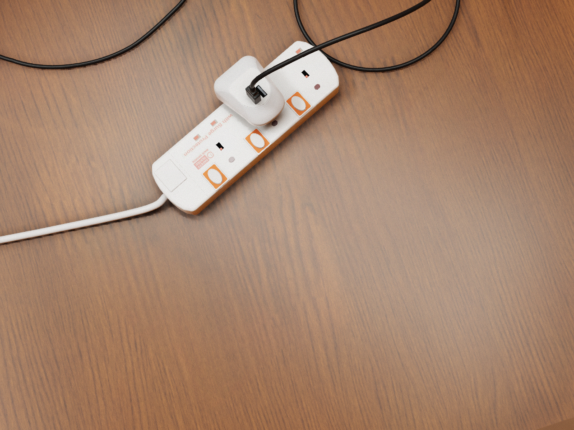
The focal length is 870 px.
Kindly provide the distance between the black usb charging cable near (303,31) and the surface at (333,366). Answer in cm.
33.1 centimeters.
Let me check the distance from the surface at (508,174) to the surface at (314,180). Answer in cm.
18.9 centimeters.
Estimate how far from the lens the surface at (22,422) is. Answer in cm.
82.1 centimeters.
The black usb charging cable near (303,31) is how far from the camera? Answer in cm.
87.1 centimeters.
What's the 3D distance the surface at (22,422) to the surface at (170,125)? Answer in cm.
31.7 centimeters.
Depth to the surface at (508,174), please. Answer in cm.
84.6 centimeters.
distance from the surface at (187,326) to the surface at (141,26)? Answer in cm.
30.6 centimeters.
